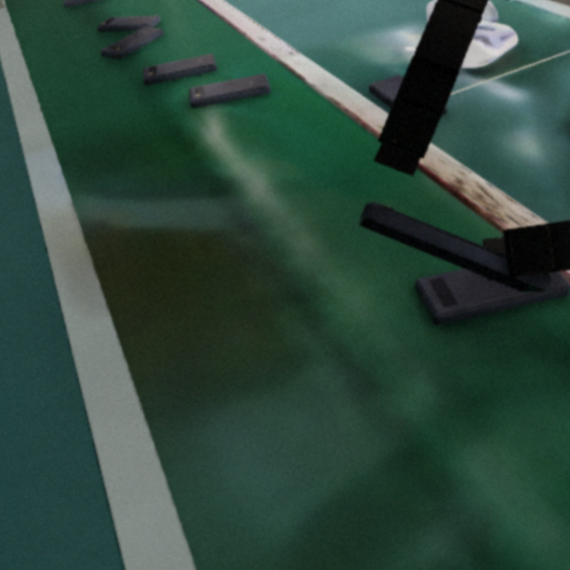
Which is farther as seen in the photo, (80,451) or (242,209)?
(242,209)

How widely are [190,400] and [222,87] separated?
0.526 metres

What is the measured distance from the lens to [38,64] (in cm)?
102.8

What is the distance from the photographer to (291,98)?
2.642 feet

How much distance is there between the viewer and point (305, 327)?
493 millimetres

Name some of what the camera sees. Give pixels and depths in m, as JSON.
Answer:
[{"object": "dark rectangular slab", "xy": [375, 217], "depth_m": 0.345}, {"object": "speckled edge strip", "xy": [226, 11], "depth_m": 1.095}]

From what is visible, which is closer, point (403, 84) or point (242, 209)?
point (403, 84)

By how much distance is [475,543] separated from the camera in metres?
0.351

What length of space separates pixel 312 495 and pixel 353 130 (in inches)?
18.49

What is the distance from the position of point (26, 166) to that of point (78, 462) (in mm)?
473

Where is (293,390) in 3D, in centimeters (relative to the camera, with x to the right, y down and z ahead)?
(0.6, 7.9, 44.8)

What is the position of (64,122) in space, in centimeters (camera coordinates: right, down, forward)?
(-31.5, -23.3, 84.2)

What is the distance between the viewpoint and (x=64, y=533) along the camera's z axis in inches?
15.16

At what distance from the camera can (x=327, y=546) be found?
0.361 metres

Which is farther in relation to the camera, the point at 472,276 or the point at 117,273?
the point at 117,273

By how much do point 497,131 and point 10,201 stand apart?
1.871ft

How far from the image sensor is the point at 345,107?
0.758 m

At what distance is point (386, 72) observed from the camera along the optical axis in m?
0.820
